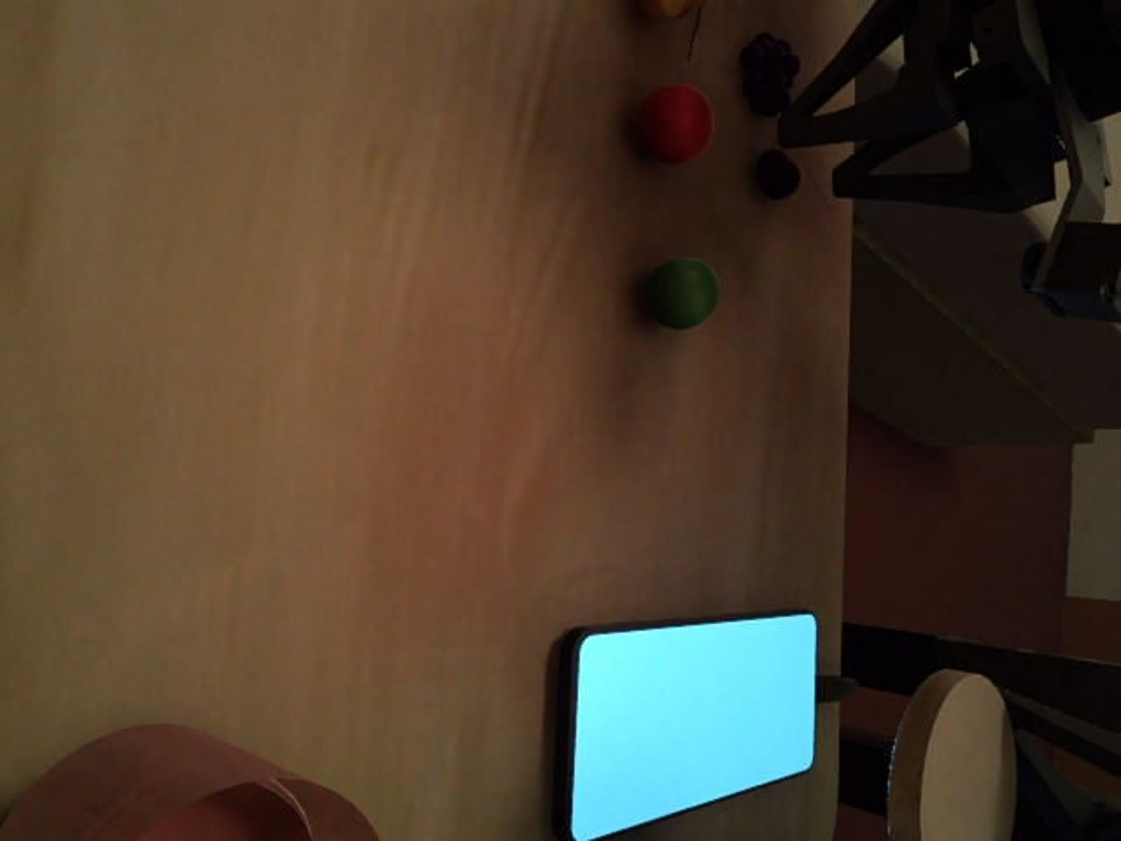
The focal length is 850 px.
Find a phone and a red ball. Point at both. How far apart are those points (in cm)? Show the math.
Phone: at (671, 740), depth: about 32.3 cm
Red ball: at (673, 116), depth: about 31.5 cm
Gap in the image plane: about 23.4 cm
Depth gap = 32.3 - 31.5 = 0.8 cm
Total distance = sqrt(gap in the image plane^2 + depth gap^2) = sqrt(23.4^2 + 0.8^2) = 23.4 cm
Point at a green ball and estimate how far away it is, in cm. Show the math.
Pixel: (673, 281)
Opposite edges: (643, 293), (719, 293)
Size in pixels = 719 - 643 = 76 px
Physical size: about 2.9 cm
Depth = focal length * physical size / size in pixels = 850 * 2.9 / 76 = 32.4 cm
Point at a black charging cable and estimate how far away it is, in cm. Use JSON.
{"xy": [829, 685], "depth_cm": 40.5}
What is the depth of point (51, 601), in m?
0.194
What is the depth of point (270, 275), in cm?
23.2
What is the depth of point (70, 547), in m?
0.197
